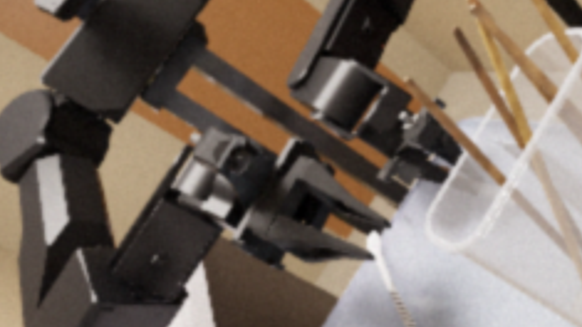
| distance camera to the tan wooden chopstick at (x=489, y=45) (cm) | 23.8 |
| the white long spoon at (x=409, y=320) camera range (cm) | 50.2 |
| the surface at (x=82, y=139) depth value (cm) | 81.9 |
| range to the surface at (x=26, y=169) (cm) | 77.7 |
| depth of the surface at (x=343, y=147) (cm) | 105.0 |
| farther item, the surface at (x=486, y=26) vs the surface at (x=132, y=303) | surface at (x=132, y=303) |
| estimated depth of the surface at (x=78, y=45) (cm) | 79.7 |
